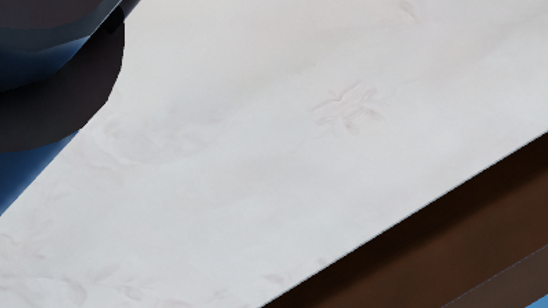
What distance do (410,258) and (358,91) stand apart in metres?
0.064

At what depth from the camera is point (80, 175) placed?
102.0 centimetres

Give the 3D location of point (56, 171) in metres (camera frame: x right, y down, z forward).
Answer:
(-0.066, 0.005, 1.023)

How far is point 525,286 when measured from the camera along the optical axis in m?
1.083

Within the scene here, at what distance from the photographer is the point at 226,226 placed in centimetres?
99.5

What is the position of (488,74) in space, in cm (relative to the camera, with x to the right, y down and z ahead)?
(6.5, -2.4, 102.6)

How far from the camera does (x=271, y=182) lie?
1.007 meters

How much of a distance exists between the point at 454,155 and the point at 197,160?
0.079 meters

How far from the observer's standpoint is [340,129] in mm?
1019

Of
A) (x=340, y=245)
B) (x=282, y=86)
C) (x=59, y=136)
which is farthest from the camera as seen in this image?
(x=282, y=86)

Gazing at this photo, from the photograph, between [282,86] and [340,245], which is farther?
[282,86]

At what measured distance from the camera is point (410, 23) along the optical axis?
1.048 metres

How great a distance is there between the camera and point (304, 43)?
1.049 metres

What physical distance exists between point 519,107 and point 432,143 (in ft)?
0.094

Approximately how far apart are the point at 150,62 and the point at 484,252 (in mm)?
127

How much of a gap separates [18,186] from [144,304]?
307 mm

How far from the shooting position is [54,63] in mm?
656

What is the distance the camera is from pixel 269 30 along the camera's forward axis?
105.7cm

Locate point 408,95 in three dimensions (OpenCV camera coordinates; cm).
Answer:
(4.1, -1.8, 102.6)

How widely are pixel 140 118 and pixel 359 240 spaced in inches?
3.86

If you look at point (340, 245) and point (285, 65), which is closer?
point (340, 245)

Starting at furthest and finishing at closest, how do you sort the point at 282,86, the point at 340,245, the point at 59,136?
the point at 282,86, the point at 340,245, the point at 59,136
